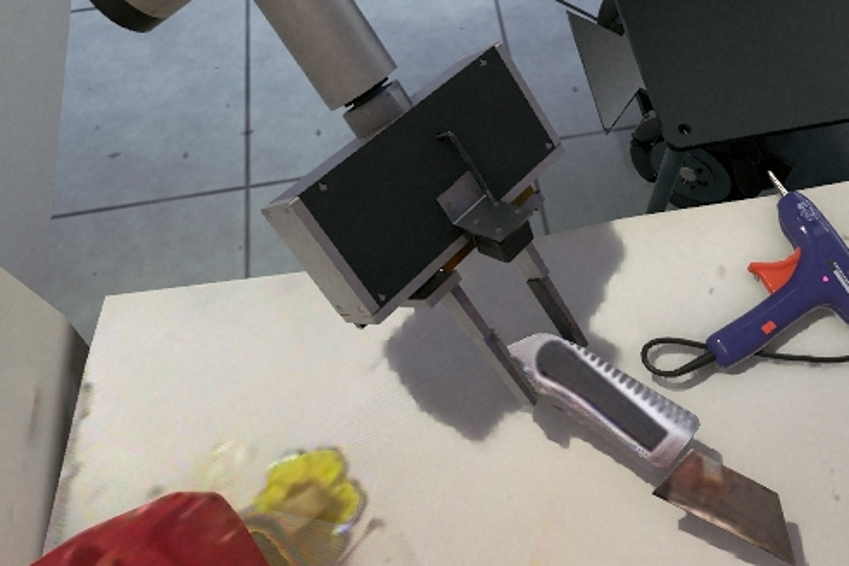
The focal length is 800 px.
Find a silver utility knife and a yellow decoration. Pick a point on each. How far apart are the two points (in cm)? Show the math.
Silver utility knife: at (606, 401), depth ~ 47.5 cm
Yellow decoration: at (318, 485), depth ~ 49.2 cm
Difference in the image plane ~ 18.4 cm
Depth difference = 49.2 - 47.5 = 1.7 cm
Distance = sqrt(difference in the image plane**2 + depth difference**2) = sqrt(18.4**2 + 1.7**2) = 18.5 cm
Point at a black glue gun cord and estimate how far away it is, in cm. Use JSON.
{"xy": [687, 368], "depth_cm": 52.1}
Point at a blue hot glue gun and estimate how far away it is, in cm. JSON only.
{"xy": [829, 285], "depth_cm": 54.1}
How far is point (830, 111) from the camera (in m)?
0.761
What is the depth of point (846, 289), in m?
0.539
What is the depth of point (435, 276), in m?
0.443
